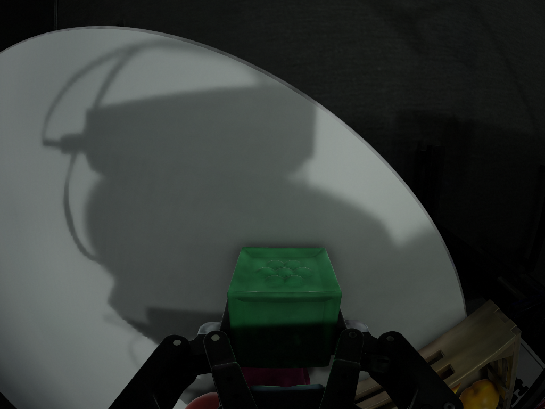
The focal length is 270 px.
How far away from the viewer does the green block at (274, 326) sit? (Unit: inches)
about 5 in
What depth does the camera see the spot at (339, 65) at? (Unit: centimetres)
about 79 cm
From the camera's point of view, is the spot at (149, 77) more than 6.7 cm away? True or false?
true
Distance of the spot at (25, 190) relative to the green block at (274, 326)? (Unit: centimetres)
about 23 cm
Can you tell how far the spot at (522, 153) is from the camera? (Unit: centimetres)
about 85 cm
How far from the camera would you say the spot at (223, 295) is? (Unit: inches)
about 7 in
